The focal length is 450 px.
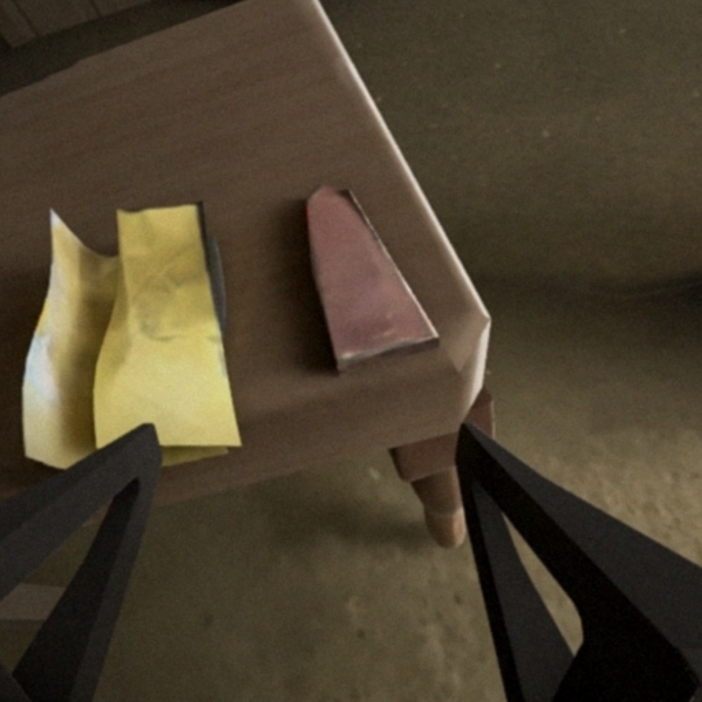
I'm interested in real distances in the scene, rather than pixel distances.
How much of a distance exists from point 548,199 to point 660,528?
0.544m

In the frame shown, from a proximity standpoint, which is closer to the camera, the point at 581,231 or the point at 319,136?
the point at 319,136

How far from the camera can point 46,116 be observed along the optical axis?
33.4 cm

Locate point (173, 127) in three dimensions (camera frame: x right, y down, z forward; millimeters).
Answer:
(-118, -150, 288)

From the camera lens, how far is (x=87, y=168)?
0.924ft

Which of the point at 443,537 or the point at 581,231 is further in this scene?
the point at 581,231

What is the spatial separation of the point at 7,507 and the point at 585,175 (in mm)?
950

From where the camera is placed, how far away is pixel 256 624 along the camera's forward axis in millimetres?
550

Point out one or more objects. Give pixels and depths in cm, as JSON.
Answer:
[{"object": "small pink sanding block", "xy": [357, 256], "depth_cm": 18.6}]

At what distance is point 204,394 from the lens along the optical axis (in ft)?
0.547

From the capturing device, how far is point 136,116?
1.004 ft

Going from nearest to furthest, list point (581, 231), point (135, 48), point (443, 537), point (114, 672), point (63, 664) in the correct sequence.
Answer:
point (63, 664) → point (135, 48) → point (443, 537) → point (114, 672) → point (581, 231)

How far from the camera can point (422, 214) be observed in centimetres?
20.6

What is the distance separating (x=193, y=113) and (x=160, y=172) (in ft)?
0.200

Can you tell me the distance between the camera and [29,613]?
456mm

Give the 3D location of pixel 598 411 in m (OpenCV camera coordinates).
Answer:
(0.324, 0.078, 0.605)

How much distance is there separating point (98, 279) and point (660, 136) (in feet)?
3.270

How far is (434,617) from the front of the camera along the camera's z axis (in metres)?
0.523
